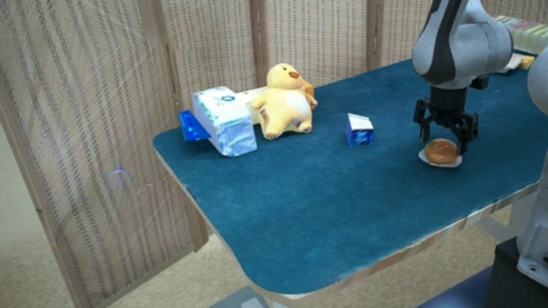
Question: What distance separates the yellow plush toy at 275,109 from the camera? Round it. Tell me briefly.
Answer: Roughly 1.3 metres.

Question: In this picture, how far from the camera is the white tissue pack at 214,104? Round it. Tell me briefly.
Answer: Maybe 1.3 metres.

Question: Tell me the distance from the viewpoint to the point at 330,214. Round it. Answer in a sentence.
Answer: The depth is 1.0 metres.

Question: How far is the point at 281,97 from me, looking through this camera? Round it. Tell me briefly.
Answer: Estimated at 1.3 metres.

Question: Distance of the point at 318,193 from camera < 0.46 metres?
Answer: No

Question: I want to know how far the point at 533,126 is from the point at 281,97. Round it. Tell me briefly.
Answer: Around 0.6 metres, point to point.

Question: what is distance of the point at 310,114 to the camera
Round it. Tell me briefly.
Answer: 1.3 metres, roughly.

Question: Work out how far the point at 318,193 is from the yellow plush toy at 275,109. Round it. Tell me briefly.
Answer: Looks like 0.3 metres.

